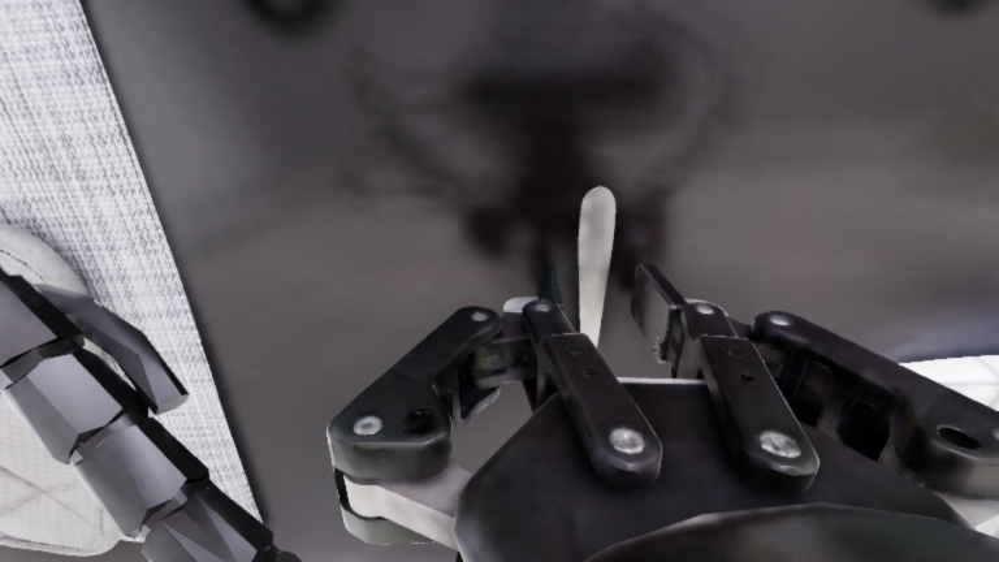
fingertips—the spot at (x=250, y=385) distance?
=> 172 mm
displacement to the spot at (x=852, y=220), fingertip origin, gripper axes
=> 101 mm right / 26 mm up / 9 mm forward
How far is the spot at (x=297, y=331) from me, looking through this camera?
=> 194 mm
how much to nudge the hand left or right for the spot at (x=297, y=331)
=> 132 mm left
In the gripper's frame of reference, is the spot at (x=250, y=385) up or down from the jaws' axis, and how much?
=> 60 mm down
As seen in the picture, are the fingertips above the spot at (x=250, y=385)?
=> yes
